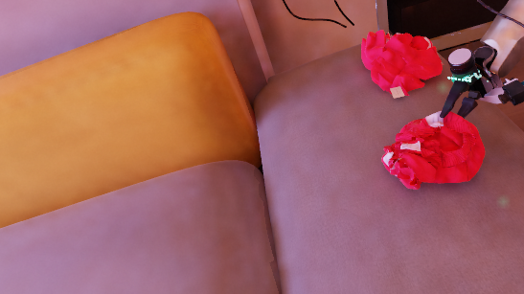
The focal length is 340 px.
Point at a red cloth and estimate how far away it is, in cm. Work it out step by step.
Position in the image: (453, 142)
Edges: (381, 158), (481, 141)
Size in the image = sqrt((481 - 381)**2 + (158 - 141)**2) = 101 px
True size ~ 18.0 cm
Distance from the camera = focal length * true size / size in the image = 340 * 18.0 / 101 = 60.6 cm
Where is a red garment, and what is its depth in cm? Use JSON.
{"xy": [408, 62], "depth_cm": 87.1}
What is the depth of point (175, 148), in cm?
104.1
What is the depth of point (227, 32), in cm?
101.3
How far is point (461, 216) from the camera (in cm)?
58.5
